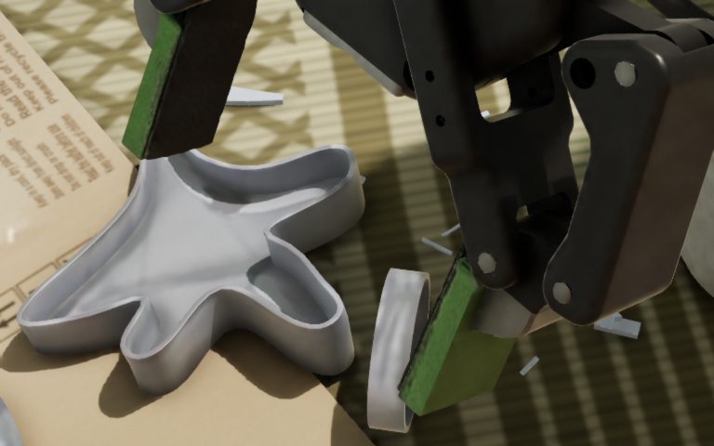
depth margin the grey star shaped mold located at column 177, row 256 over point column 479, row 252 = 20in
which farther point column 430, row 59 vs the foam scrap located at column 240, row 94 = the foam scrap located at column 240, row 94
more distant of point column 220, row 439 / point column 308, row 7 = point column 220, row 439
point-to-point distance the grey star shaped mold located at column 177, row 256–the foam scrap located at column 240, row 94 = 4in
